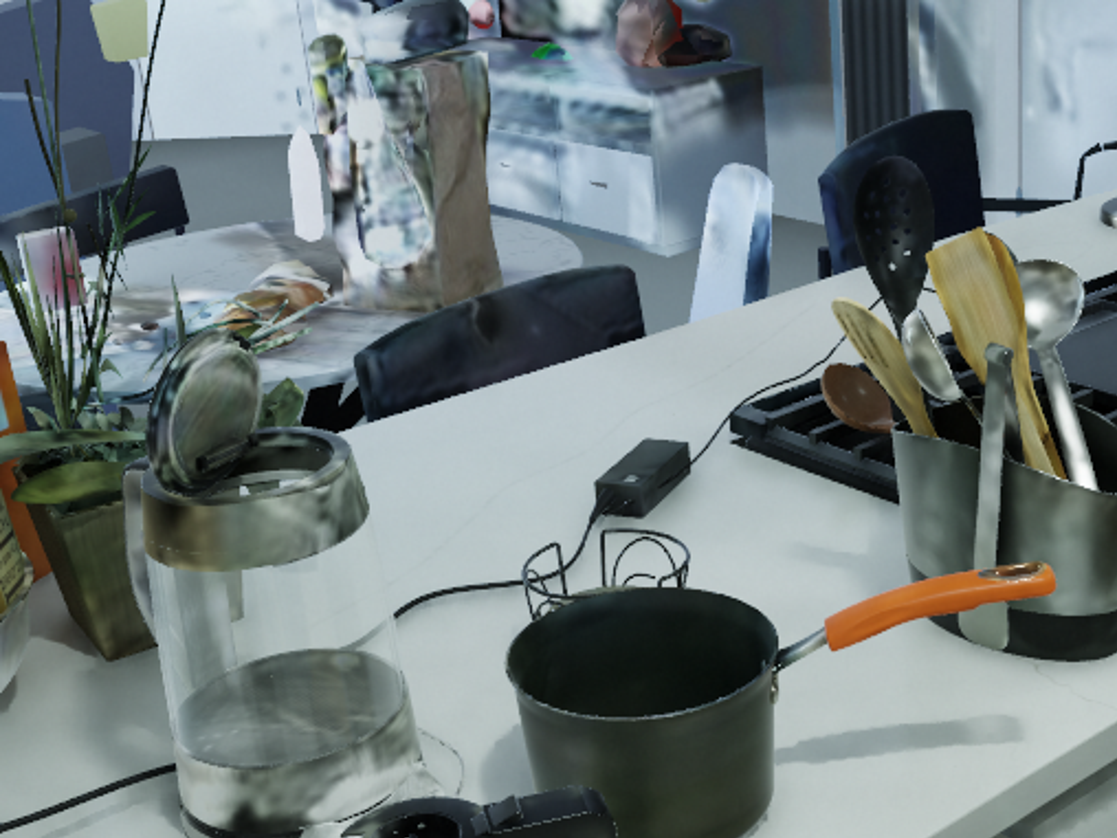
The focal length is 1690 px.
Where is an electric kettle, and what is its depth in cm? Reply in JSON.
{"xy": [267, 641], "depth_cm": 100.0}
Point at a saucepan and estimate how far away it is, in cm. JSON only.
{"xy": [682, 735], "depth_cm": 97.5}
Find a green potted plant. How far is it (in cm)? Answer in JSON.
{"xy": [78, 542], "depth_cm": 126.3}
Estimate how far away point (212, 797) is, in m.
1.043
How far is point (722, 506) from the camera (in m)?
1.511
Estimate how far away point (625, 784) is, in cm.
98.5
